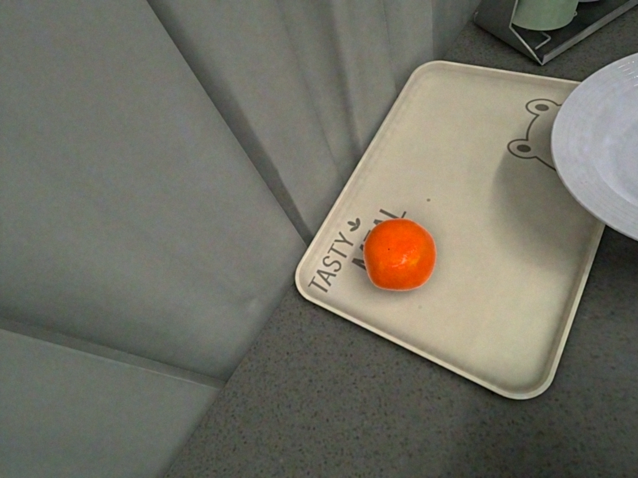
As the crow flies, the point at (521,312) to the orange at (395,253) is 14.0 cm.
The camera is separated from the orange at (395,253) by 37.8 cm.
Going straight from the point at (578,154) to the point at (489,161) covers 12.0 cm.
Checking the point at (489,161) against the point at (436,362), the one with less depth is the point at (436,362).
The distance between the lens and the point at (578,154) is 36.1 cm.
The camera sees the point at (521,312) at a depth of 39.1 cm.
